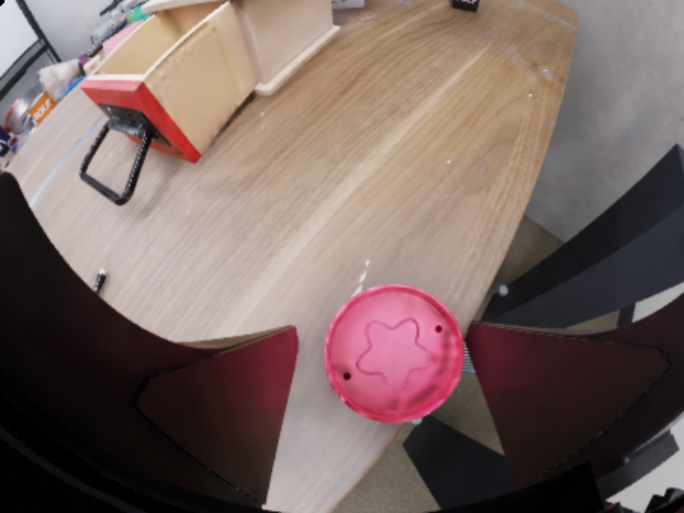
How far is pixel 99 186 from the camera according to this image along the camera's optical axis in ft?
0.58

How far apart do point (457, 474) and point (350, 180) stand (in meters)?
0.54

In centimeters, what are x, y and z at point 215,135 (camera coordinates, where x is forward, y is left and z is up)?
(22.3, 10.9, 10.2)

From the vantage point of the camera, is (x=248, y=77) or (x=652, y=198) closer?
(x=248, y=77)

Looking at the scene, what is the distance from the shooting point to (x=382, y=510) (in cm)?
75.5

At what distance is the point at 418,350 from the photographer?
119 millimetres

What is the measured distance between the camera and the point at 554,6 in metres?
0.39

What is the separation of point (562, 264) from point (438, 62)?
1.777 ft

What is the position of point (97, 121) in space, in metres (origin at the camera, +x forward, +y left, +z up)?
(0.271, 0.327, 0.176)

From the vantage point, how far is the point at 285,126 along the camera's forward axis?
226 mm

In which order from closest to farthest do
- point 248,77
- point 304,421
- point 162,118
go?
point 304,421
point 162,118
point 248,77

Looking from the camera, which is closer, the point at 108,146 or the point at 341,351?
the point at 341,351

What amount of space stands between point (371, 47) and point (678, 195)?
0.45 meters

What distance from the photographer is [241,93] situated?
225 millimetres

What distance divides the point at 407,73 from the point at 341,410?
29.0 centimetres

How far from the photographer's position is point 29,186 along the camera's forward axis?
0.25 meters

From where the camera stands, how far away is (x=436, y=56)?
261 millimetres
